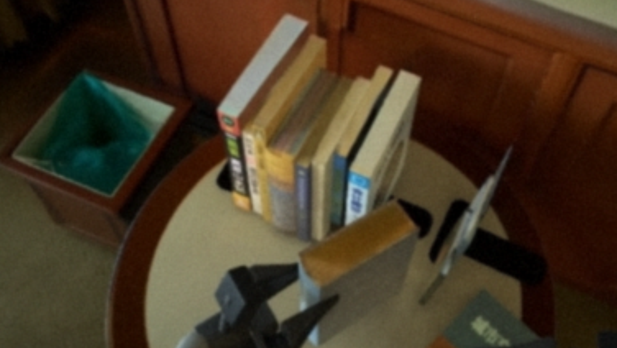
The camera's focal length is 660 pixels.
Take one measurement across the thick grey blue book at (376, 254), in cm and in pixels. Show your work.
Actual size ≈ 16.7 cm
Edge pixels: (300, 305), (419, 227)
Size in pixels = √((419 - 300)² + (305 - 227)²) = 142 px
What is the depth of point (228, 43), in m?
1.165
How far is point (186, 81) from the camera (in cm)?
131.8
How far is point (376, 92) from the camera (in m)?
0.855
